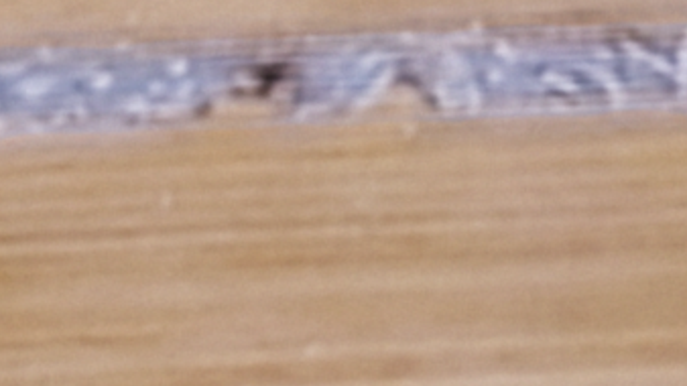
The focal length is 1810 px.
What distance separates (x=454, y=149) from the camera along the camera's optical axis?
12.35 inches

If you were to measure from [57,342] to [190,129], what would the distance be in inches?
1.86

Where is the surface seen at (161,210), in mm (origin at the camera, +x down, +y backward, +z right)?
(3, -308, -30)

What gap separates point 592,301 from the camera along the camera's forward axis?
29.3 centimetres

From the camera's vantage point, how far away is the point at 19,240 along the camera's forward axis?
0.31 m

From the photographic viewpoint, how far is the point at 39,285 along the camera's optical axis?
0.30m

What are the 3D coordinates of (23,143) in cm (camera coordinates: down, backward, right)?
(-0.9, -31.8, -5.5)

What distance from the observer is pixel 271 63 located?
32.7 centimetres

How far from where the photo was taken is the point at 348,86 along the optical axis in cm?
32.3

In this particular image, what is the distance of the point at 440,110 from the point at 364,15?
0.088 feet

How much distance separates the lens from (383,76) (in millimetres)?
325

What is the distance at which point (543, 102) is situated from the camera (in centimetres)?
31.9

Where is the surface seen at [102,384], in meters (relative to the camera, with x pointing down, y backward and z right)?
(0.030, -0.288, -0.037)

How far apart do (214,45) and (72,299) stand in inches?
2.30

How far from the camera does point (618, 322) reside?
0.29 m
